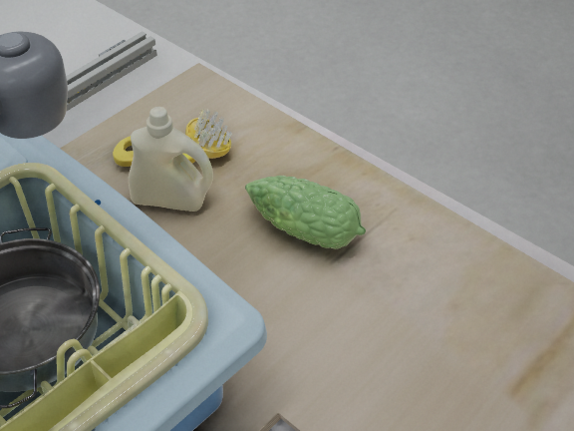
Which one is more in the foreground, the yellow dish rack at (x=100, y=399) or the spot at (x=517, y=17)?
yellow dish rack at (x=100, y=399)

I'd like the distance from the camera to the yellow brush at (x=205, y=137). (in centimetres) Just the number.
63.3

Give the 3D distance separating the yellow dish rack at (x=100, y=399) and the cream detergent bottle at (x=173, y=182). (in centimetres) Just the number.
22.4

